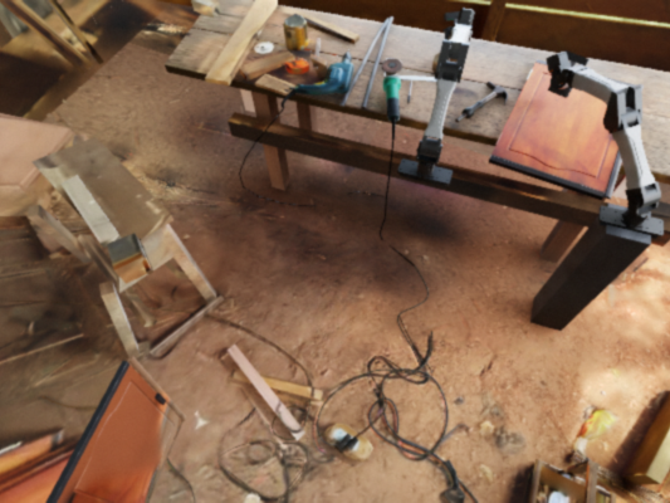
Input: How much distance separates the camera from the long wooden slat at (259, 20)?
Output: Estimated at 7.5 feet.
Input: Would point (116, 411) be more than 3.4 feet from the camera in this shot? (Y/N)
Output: Y
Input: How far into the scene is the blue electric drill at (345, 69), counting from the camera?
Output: About 6.6 feet.
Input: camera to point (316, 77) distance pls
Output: Depth: 6.8 feet.
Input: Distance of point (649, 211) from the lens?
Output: I'd estimate 5.0 feet.
